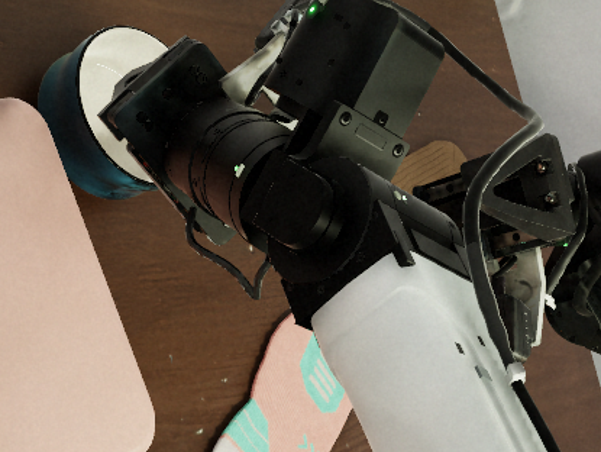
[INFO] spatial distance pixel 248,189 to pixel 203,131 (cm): 6.3
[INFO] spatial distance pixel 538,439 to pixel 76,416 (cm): 28.7
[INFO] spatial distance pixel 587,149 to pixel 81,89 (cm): 73.9
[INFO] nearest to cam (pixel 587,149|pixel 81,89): pixel 81,89
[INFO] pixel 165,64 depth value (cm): 63.1
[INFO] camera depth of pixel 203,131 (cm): 59.9
